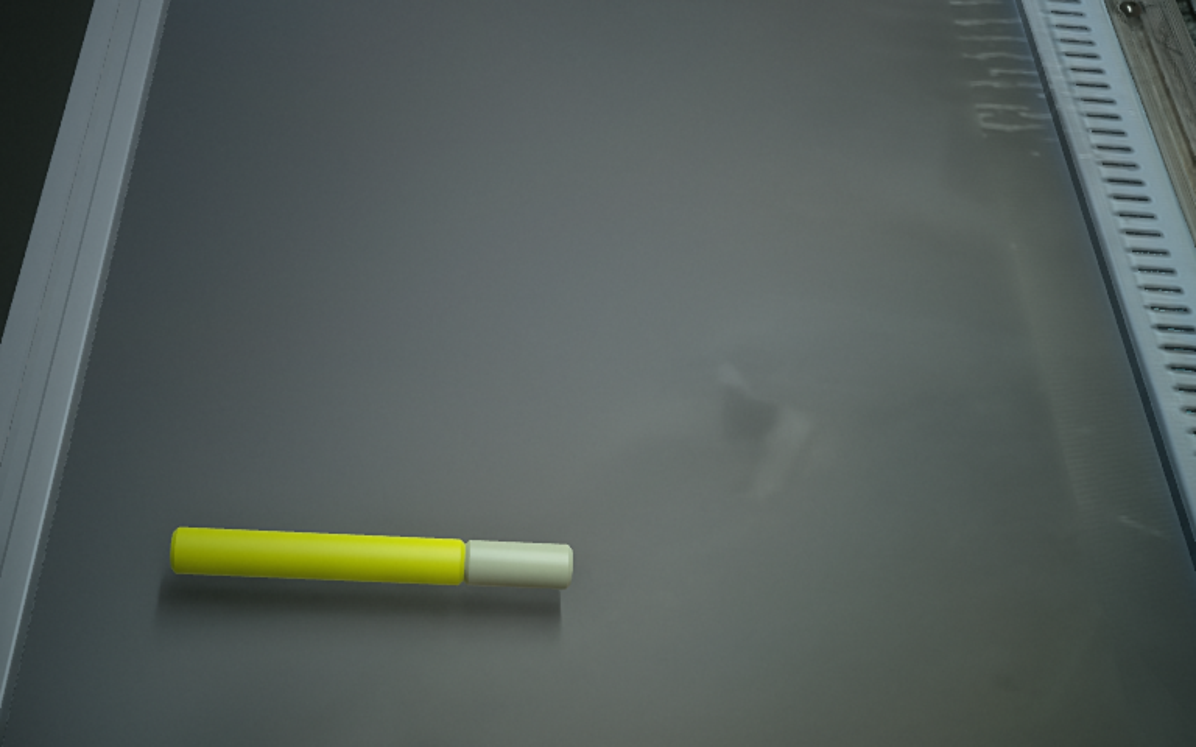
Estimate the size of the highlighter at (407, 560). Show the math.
Real span ≈ 12.7 cm
Edges: (171, 550), (572, 567)
Span in the image = √((572 − 171)² + (567 − 550)²) = 401 px
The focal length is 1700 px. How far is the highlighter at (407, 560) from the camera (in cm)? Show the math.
Depth = focal length × real span ÷ span in the image = 1700 × 12.7 ÷ 401 = 53.8 cm
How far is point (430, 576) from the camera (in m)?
0.547
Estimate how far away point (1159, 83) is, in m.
0.814
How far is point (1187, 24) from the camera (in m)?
0.852
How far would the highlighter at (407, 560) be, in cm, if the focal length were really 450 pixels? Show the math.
Depth = focal length × real span ÷ span in the image = 450 × 12.7 ÷ 401 = 14.3 cm
